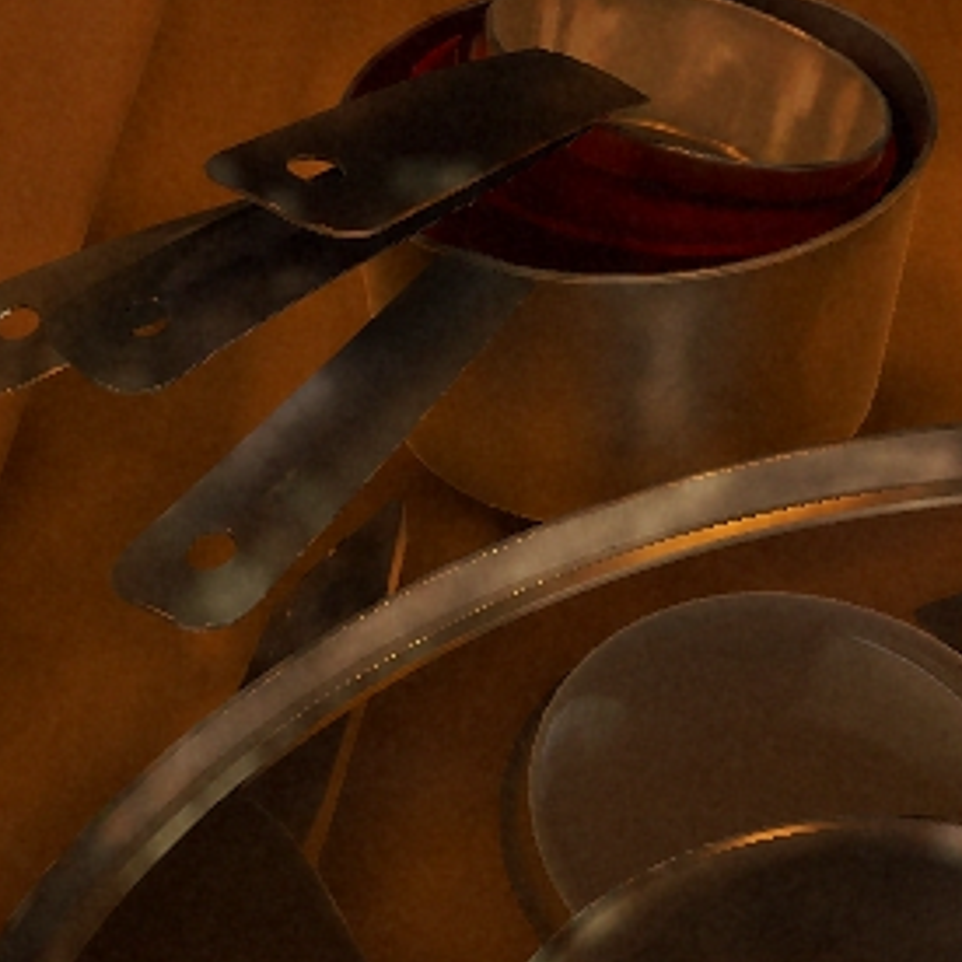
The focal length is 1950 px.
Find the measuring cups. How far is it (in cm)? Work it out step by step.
Position in the image: (708, 138)
Edge pixels: (381, 49), (523, 517)
Size in the image = √((523 - 381)² + (517 - 49)²) = 489 px
Physical size ≈ 7.5 cm
Distance = focal length · physical size / size in the image = 1950 · 7.5 / 489 = 29.9 cm
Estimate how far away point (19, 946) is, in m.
0.195
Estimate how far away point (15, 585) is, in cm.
27.7
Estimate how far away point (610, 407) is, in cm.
26.5
